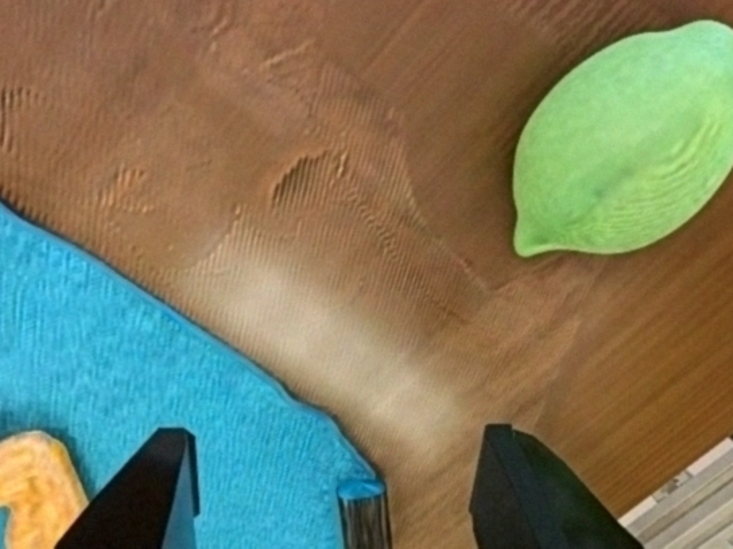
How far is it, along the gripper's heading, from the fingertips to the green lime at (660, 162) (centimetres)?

2.4cm

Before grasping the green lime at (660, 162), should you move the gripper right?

yes

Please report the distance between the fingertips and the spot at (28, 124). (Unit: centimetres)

12.1cm

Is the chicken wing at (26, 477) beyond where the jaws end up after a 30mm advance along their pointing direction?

yes

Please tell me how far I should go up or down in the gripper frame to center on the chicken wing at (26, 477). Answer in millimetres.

down: 50mm

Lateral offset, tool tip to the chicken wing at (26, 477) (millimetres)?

left: 94mm

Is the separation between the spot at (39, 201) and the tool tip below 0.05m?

no

